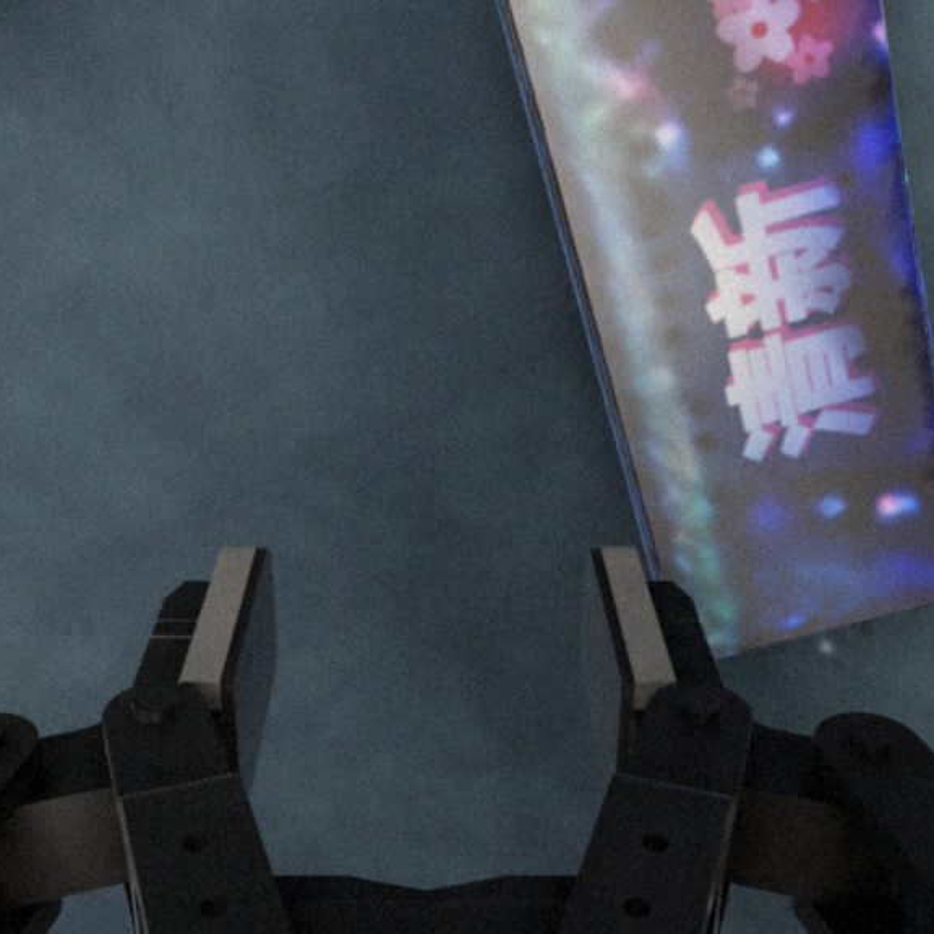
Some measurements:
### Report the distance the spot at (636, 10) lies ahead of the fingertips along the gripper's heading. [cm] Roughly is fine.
Around 3cm forward.

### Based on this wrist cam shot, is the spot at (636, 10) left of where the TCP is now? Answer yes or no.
no

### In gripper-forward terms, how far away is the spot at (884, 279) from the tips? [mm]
The spot at (884, 279) is 29mm ahead.

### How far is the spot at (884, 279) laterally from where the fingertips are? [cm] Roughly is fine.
Estimate: 7cm to the right.

